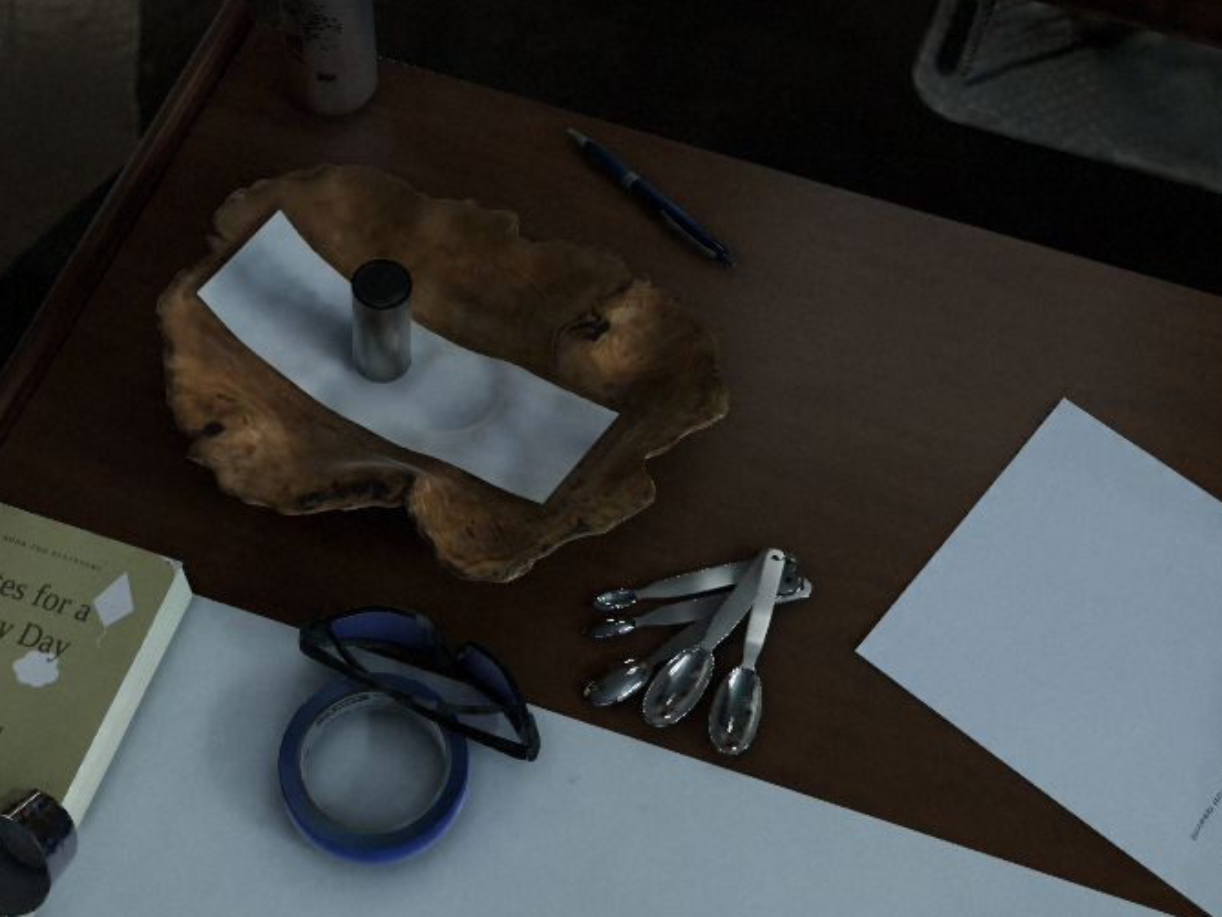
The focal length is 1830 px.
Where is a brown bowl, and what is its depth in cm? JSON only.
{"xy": [612, 327], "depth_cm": 103.9}
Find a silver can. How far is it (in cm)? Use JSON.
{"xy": [315, 19], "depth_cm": 109.0}
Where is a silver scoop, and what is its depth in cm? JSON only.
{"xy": [13, 861], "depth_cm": 86.1}
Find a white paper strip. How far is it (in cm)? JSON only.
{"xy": [263, 278], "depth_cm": 105.5}
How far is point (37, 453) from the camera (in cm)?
102.4
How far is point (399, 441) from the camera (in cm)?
102.4
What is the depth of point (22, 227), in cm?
162.0
